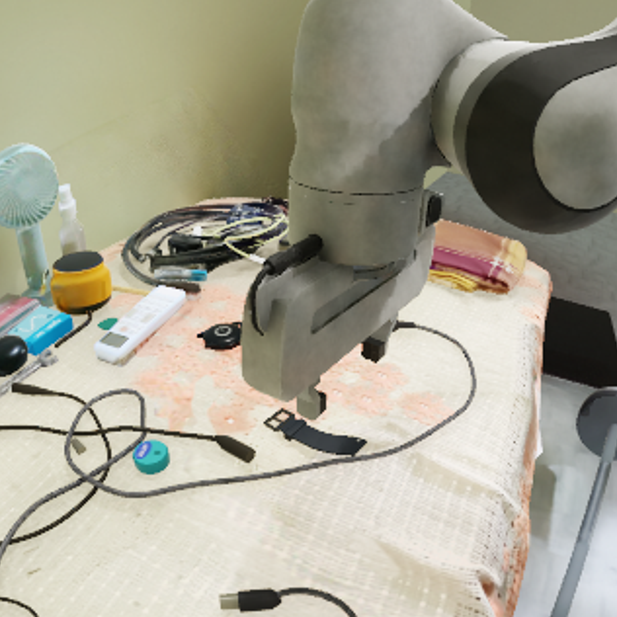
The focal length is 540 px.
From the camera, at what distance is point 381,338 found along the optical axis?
45.2 cm

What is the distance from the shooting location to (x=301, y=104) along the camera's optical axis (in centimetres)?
30.5

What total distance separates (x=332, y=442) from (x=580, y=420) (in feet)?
2.820

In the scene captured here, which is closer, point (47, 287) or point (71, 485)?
point (71, 485)

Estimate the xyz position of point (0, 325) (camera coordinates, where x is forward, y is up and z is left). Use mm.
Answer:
(585, -10, 371)

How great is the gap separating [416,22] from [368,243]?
134 mm

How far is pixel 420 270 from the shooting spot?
443 millimetres

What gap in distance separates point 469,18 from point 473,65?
53mm

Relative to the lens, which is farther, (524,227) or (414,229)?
(414,229)

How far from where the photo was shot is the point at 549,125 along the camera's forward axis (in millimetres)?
213

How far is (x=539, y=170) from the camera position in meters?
0.223

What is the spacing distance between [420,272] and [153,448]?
0.268 meters

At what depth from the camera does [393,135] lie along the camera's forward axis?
0.299 m

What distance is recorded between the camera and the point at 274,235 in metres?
0.793

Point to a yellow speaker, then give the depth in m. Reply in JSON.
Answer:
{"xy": [71, 289], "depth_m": 0.625}

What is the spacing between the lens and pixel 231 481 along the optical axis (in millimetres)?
416

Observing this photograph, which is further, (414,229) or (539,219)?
(414,229)

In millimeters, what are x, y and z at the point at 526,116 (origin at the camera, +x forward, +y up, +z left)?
(216, 87, -92)
